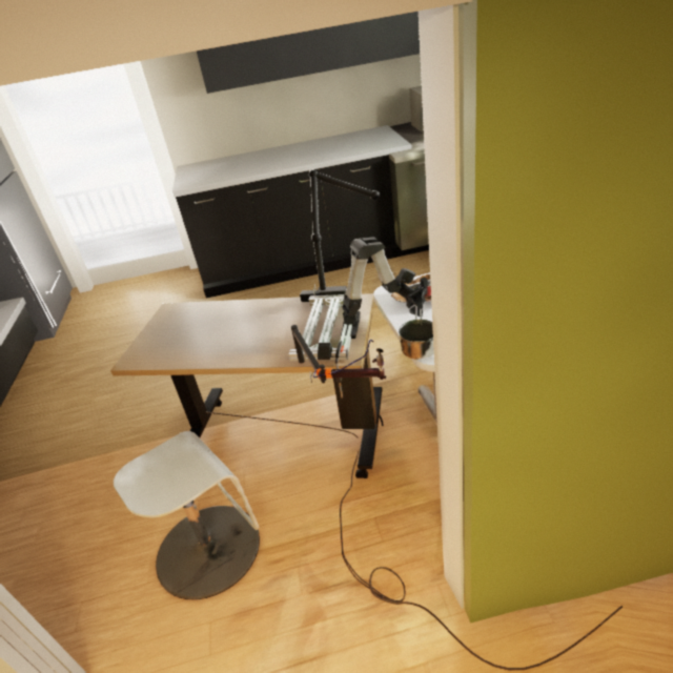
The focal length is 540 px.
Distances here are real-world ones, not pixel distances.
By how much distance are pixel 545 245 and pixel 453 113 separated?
35.9 cm

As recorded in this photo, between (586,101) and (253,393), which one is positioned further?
(253,393)

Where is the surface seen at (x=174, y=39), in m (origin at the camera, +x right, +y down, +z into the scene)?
(-0.259, -0.473, 0.855)

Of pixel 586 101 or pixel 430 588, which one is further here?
pixel 430 588

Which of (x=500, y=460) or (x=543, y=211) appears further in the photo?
(x=500, y=460)

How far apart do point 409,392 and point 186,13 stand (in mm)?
2624

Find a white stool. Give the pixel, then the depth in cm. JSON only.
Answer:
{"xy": [220, 536], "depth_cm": 250.2}

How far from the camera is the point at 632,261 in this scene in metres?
1.260

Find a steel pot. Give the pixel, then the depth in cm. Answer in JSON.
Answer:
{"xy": [416, 347], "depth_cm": 226.2}

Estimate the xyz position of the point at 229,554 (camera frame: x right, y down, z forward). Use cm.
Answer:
(-48.3, 98.8, 243.0)

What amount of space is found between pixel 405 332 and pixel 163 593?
1559 millimetres

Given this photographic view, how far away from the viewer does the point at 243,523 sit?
2574 mm

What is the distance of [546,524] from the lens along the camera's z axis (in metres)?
1.791

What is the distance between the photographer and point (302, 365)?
235.8 cm

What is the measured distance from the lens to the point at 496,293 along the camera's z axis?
48.67 inches

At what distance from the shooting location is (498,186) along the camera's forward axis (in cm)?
109.1

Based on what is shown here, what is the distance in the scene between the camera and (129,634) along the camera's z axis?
221.1 cm

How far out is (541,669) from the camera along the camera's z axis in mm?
1898

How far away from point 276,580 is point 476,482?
1.172 m
